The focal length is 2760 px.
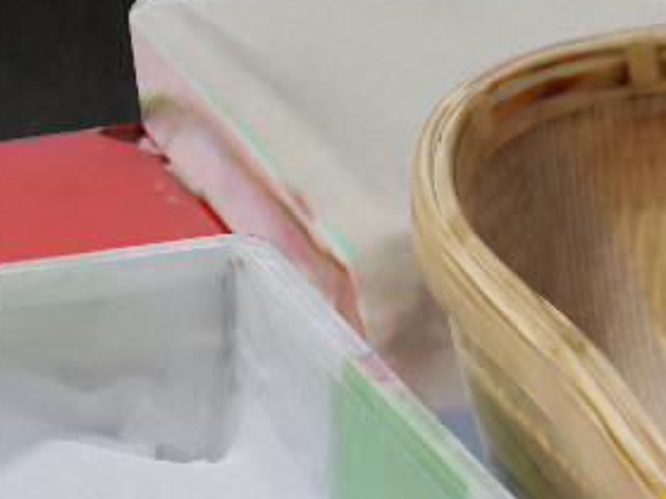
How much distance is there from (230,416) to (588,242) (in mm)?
222

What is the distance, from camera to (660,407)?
4.612 ft

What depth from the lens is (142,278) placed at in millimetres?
1480

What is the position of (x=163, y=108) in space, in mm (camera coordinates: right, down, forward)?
(-136, -113, 2227)

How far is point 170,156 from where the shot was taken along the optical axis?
2.241 metres

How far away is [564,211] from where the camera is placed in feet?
4.624

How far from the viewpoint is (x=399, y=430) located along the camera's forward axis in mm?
1268

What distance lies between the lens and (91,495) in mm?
1408

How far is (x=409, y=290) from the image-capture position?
5.688 feet

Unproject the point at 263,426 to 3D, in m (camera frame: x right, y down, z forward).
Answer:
(-0.036, 0.092, 1.436)

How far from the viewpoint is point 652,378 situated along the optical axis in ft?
4.640

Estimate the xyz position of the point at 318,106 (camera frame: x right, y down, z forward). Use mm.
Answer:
(-10, -103, 1992)

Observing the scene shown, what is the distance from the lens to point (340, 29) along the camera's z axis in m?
2.163
